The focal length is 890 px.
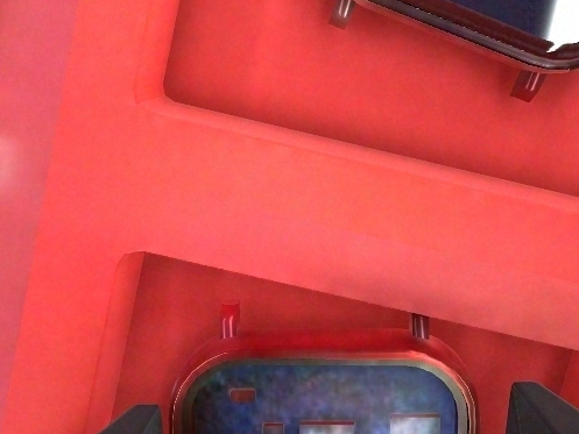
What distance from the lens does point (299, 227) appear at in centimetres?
9.4

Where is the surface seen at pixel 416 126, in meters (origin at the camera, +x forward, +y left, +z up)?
(0.106, -0.015, 0.011)

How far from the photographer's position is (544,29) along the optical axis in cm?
9.0

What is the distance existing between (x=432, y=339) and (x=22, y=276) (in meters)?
0.046

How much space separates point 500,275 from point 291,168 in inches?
0.97

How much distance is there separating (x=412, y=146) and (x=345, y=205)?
0.017 m

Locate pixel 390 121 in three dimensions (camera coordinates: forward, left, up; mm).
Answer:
(106, -12, 11)

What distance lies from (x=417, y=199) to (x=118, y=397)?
47mm

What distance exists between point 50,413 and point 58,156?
28 millimetres

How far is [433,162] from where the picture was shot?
4.18 inches

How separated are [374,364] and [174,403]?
0.075 ft

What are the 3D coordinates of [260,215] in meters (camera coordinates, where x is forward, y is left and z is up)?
(0.094, 0.003, 0.000)

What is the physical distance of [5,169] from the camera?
0.094 metres

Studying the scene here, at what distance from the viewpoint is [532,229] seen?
9.3 centimetres

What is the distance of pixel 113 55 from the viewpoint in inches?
3.59

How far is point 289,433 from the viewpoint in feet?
0.342

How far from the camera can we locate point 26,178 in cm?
9.4

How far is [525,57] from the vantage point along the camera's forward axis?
92mm
